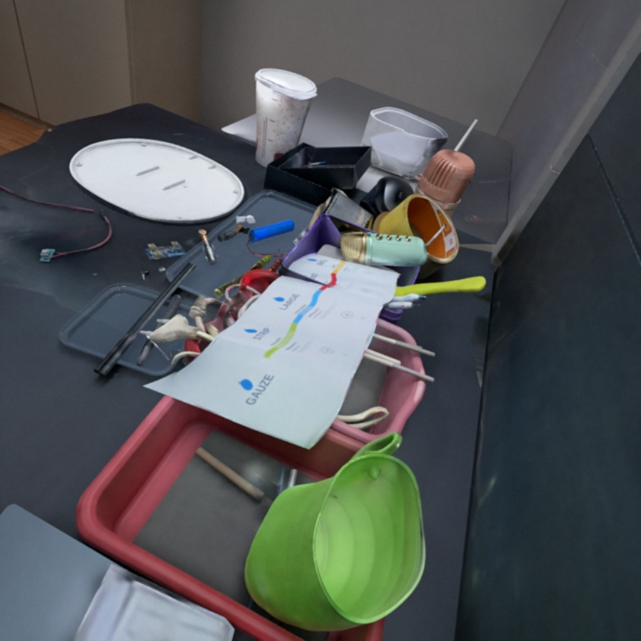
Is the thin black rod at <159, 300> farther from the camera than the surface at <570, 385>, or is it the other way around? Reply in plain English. It would be the thin black rod at <159, 300>.
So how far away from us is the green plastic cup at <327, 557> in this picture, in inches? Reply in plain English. 11 inches, roughly.
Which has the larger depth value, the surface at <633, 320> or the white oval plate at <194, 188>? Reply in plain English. The white oval plate at <194, 188>, I'd say.
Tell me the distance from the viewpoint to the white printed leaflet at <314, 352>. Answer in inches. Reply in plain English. It's about 12 inches away.
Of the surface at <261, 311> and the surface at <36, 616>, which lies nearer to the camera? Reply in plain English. The surface at <36, 616> is closest.
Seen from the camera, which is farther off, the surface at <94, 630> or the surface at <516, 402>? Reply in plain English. The surface at <516, 402> is more distant.
